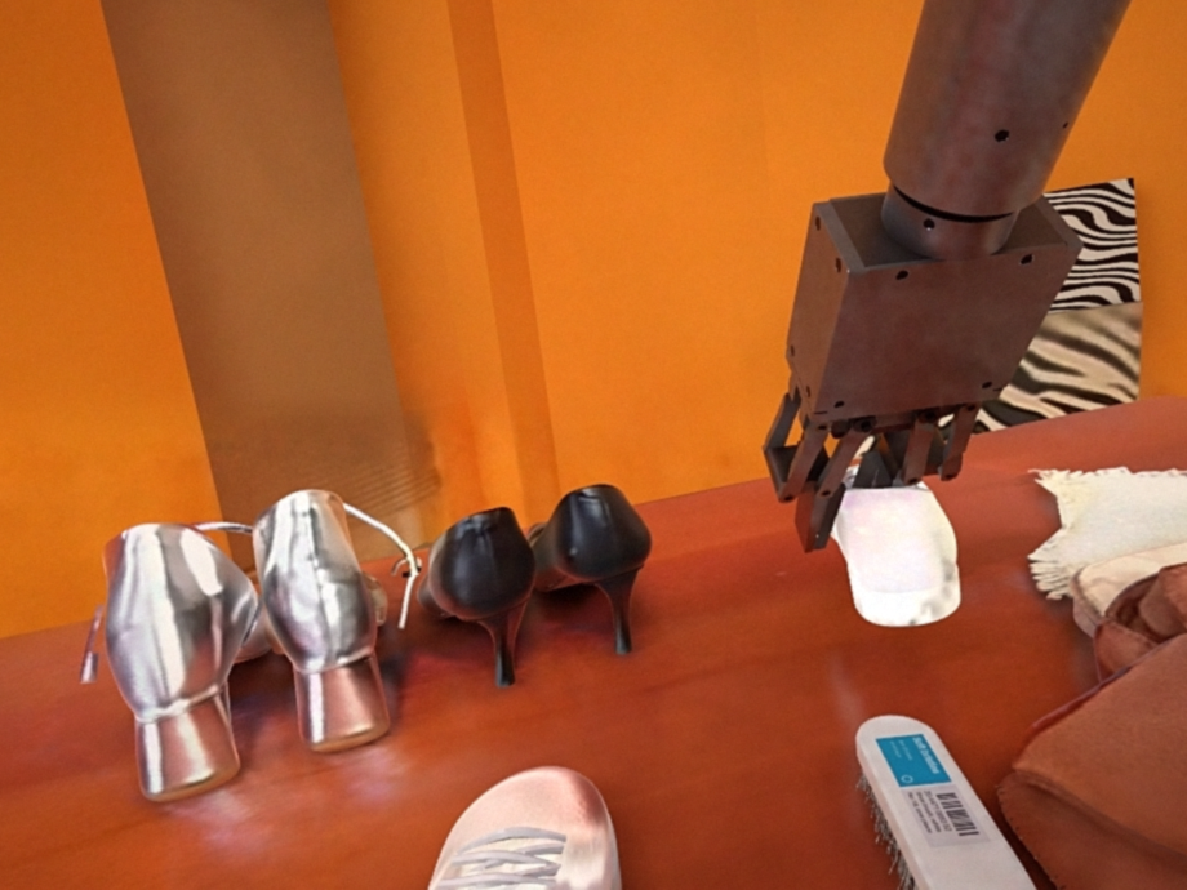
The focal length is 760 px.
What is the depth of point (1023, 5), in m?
0.18
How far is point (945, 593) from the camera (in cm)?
37.3
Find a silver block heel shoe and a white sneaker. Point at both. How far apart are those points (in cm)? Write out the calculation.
Silver block heel shoe: pixel (319, 605), depth ≈ 40.0 cm
White sneaker: pixel (916, 546), depth ≈ 36.7 cm
Difference in the image plane ≈ 30.5 cm
Depth difference = 40.0 − 36.7 = 3.3 cm
Total distance = √(difference in the image plane² + depth difference²) = √(30.5² + 3.3²) = 30.7 cm
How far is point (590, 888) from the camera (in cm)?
26.5
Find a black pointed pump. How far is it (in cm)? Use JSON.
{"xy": [607, 543], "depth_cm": 45.4}
